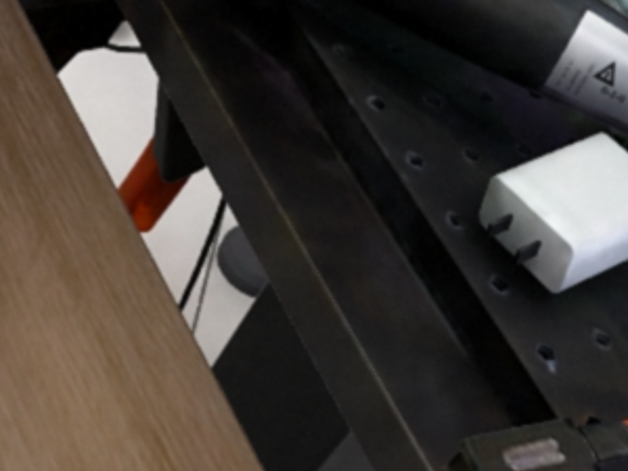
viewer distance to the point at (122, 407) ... 0.315m
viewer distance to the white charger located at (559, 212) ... 0.376m
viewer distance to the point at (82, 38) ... 0.487m
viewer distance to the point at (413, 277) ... 0.387m
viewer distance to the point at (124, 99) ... 1.477m
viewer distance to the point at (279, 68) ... 0.427m
